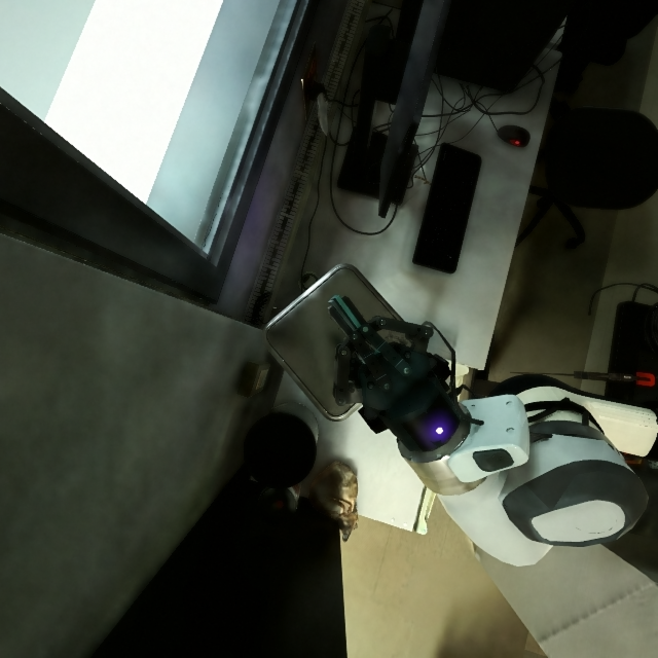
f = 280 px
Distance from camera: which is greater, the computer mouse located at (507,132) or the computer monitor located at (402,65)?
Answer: The computer mouse.
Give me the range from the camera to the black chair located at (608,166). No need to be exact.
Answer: Approximately 124 centimeters.
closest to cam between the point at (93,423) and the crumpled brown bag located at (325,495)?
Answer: The point at (93,423).
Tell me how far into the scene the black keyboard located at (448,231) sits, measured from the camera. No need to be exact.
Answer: Approximately 95 centimeters.
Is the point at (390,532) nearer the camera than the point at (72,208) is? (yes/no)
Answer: No.
